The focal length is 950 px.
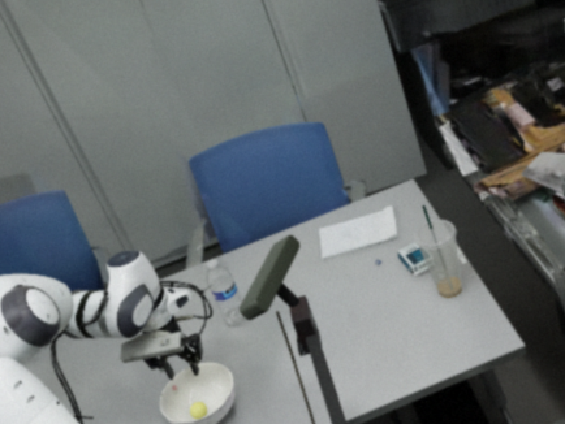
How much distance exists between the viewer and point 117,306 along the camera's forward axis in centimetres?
191.3

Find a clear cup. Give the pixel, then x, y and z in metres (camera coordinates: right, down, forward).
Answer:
[438,260], at (0.366, 0.115, 2.225)

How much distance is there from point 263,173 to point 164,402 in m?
0.931

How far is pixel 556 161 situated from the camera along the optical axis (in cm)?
243.7

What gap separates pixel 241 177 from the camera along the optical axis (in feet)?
9.730

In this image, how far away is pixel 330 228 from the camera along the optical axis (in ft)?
8.751

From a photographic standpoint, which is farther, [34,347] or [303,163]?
[303,163]

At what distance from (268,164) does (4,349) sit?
150.6cm

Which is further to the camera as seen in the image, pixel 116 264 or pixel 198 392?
pixel 198 392

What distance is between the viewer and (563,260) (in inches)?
89.68

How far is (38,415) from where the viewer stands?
147.8cm

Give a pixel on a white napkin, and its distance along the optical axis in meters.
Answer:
(385, 232), 2.576 meters

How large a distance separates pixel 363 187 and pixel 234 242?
1.508 feet

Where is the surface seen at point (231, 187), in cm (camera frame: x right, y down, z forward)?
(-16.0, -7.6, 297.8)

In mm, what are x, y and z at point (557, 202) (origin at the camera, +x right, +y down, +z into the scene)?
(684, -23, 2322)

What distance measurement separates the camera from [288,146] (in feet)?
9.553

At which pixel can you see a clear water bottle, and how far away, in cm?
(224, 278), 238.1 cm

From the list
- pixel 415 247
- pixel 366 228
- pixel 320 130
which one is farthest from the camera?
pixel 320 130

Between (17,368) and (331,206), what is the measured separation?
155.5 cm

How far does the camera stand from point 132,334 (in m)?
1.936
